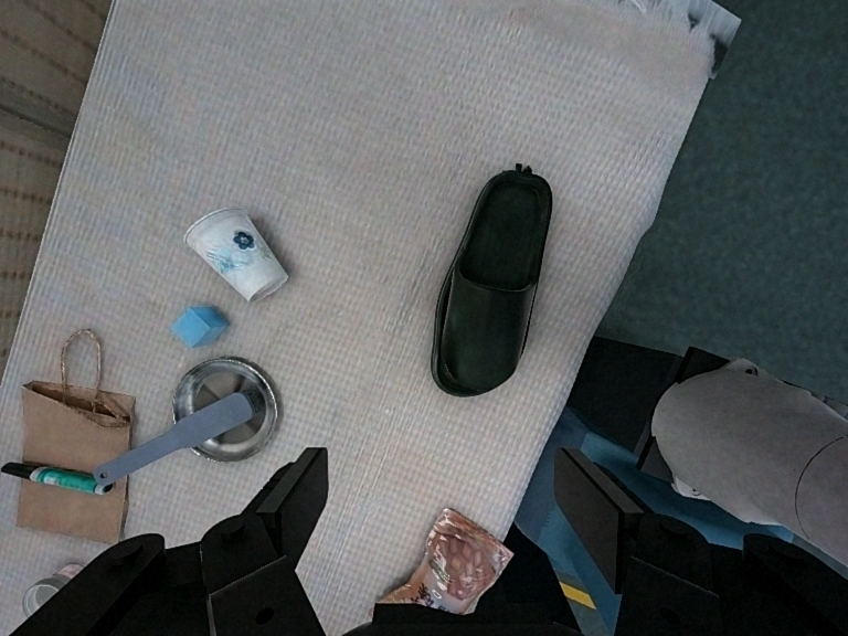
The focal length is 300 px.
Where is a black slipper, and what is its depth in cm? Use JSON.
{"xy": [484, 328], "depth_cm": 31.6}
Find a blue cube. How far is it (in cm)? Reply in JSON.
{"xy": [211, 326], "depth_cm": 36.4}
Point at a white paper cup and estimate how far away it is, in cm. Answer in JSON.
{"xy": [235, 239], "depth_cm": 33.0}
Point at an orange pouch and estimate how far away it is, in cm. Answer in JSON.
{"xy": [459, 551], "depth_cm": 38.5}
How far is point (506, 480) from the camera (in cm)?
40.0
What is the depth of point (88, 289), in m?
0.398
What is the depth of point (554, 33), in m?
0.364
